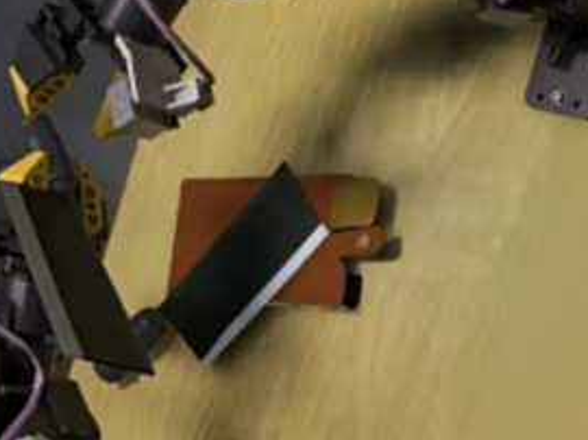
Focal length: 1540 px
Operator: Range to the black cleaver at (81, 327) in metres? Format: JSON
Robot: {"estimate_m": 1.11}
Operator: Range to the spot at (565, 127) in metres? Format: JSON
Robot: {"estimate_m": 1.25}
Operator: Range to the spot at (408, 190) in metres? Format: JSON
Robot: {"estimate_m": 1.34}
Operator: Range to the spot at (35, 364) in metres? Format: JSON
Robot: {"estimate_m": 1.18}
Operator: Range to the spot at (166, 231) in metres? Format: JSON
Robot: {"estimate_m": 1.53}
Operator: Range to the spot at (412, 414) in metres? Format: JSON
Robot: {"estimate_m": 1.29}
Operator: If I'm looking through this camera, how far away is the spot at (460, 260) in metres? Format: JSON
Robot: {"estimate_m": 1.29}
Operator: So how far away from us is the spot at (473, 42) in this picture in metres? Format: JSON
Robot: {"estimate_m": 1.32}
